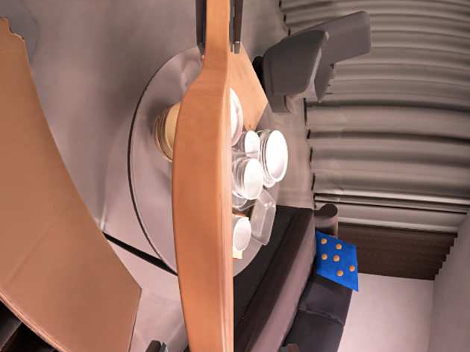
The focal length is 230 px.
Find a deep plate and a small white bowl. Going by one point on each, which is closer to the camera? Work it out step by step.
Deep plate: at (272, 147), depth ≈ 86.4 cm
Small white bowl: at (254, 191), depth ≈ 65.5 cm
Depths: 65.5 < 86.4
Answer: small white bowl
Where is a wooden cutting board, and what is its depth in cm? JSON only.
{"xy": [210, 155], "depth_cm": 6.6}
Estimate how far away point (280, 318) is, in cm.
140.6
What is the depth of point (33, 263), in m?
0.13
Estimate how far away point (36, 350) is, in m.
0.14
